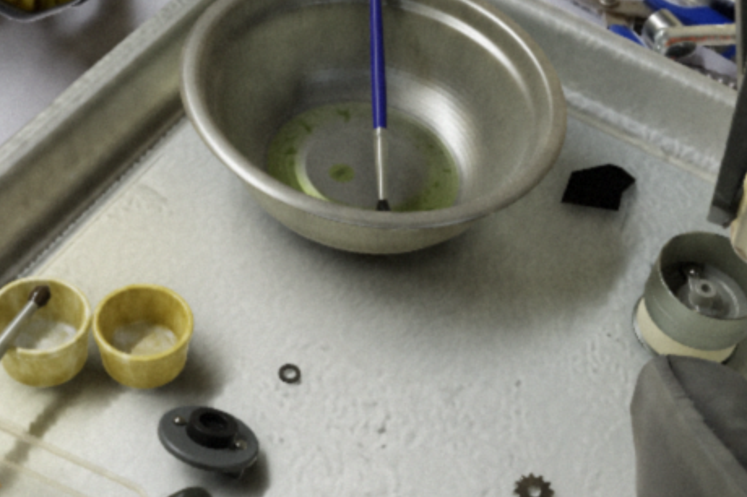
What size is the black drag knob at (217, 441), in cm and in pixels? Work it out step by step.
True span ≈ 3.0 cm
Edges: (159, 422), (256, 455)
Span in the image = √((256 - 159)² + (455 - 422)²) = 102 px
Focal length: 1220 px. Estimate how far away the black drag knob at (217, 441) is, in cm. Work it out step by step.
Depth = focal length · true span / span in the image = 1220 · 3.0 / 102 = 35.9 cm
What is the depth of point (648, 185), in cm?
48.6
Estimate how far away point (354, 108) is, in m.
0.479
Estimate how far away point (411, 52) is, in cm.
47.9
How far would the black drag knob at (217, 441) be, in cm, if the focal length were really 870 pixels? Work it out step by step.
Depth = focal length · true span / span in the image = 870 · 3.0 / 102 = 25.6 cm
